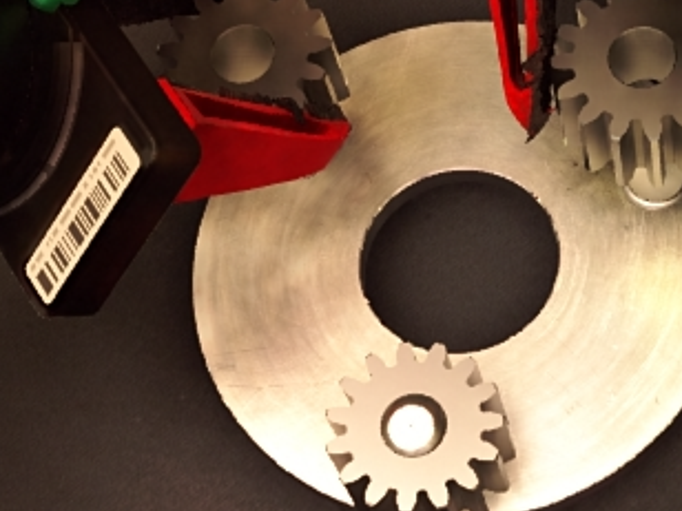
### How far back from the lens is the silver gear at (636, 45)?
481mm

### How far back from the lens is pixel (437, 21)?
563mm

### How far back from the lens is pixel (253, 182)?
477mm

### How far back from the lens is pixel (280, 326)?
526mm

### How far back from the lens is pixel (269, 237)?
536mm

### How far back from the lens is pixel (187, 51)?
498mm

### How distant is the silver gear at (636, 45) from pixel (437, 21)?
94mm

